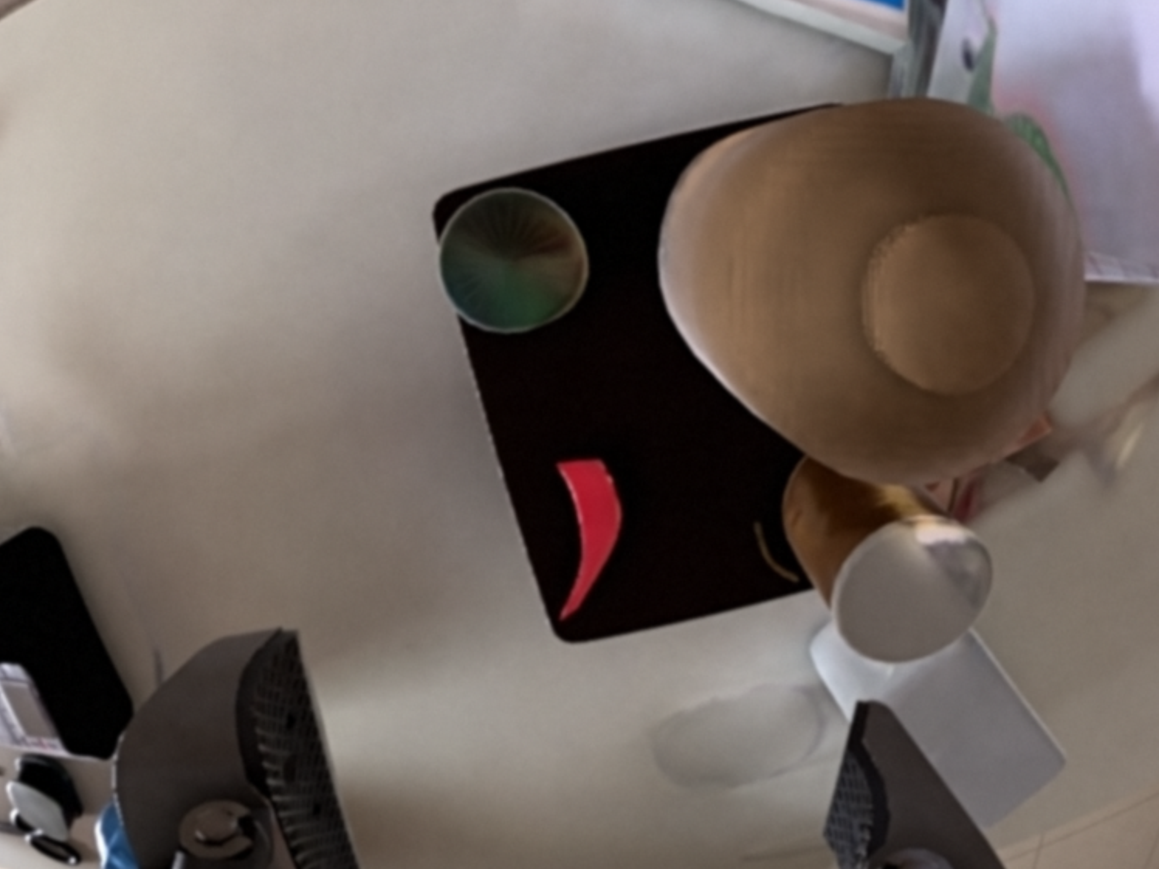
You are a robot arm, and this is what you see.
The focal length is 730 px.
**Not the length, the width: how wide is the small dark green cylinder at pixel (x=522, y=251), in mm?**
35 millimeters

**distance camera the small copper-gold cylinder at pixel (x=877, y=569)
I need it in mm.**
163 millimeters

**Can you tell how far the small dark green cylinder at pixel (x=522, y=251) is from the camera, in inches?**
6.7 inches

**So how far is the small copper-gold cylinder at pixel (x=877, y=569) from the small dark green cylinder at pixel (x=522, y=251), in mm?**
115 millimeters

